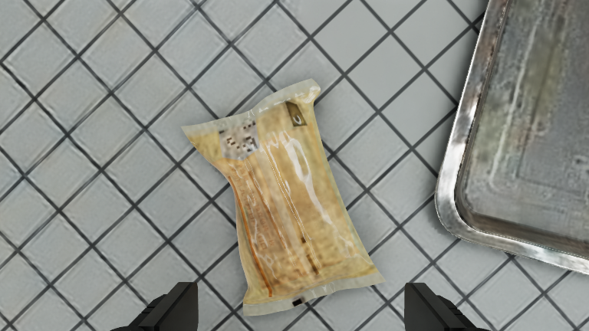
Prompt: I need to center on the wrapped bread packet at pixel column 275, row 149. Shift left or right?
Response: left

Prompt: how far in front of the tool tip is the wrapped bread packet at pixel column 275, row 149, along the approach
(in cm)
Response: about 8.3 cm

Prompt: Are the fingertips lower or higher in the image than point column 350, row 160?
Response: lower

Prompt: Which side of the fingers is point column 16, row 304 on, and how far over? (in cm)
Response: 22.8 cm to the left

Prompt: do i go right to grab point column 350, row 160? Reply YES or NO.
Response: YES

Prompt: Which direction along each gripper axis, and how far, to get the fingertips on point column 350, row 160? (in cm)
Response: 3.8 cm to the right, 5.6 cm up, 11.6 cm forward

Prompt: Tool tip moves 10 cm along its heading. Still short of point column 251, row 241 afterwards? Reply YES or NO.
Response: NO

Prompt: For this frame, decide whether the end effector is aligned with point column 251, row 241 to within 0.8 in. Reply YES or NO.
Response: NO

